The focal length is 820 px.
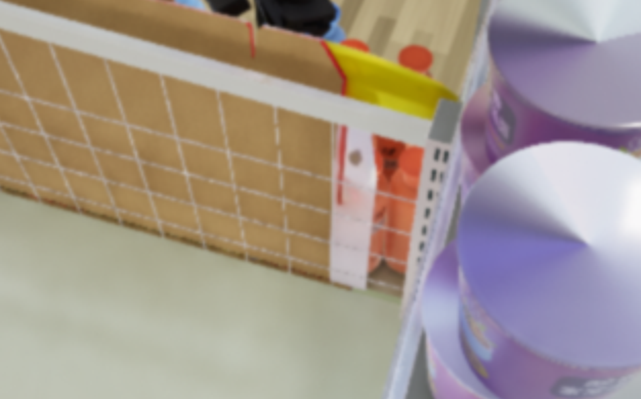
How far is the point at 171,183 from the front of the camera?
105.0 cm

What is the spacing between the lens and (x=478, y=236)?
416 mm

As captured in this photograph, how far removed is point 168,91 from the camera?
0.933 meters

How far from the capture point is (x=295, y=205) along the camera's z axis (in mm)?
999

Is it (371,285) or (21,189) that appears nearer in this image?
(371,285)

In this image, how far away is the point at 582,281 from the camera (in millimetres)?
400

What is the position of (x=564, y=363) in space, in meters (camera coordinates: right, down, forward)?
(0.116, 0.078, 0.377)

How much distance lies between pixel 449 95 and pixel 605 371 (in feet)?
1.509

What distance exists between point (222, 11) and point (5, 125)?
335 millimetres

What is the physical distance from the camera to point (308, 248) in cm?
105.9

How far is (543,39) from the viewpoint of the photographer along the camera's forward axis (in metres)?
0.497

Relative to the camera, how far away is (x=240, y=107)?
913 mm

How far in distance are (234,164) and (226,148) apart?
2.5 centimetres

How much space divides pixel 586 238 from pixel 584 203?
2.2 cm

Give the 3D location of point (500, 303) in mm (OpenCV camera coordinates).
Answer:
(89, 51, 394)

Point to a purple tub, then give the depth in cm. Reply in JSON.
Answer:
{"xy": [551, 309], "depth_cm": 39.1}

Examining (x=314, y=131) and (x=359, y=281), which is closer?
(x=314, y=131)
